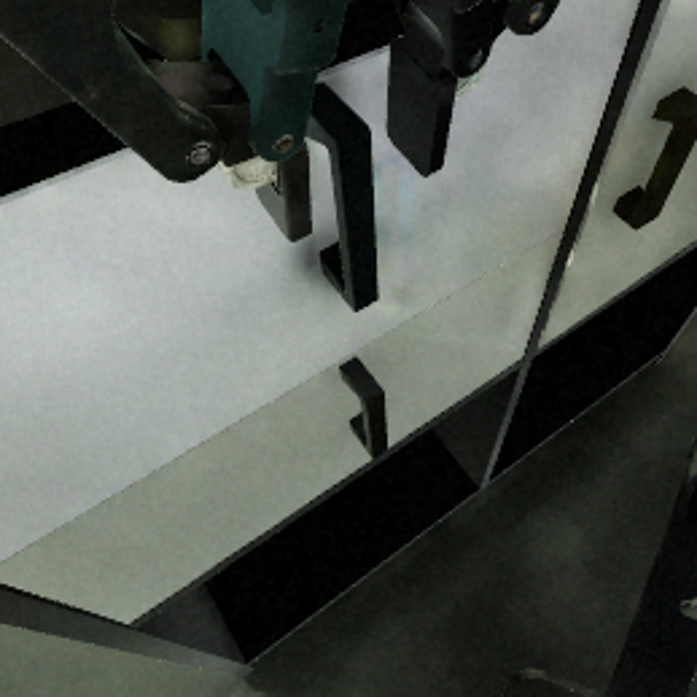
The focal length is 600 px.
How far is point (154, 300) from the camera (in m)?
0.204
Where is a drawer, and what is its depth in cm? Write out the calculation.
Pixel: (251, 472)
Endpoints: (52, 599), (537, 311)
Span in pixels = sqrt((537 - 52)^2 + (599 - 311)^2) = 564 px
True span: about 34.1 cm
Depth = focal length * true span / span in pixels = 600 * 34.1 / 564 = 36.3 cm
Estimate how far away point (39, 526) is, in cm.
25.4
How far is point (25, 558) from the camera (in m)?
0.265
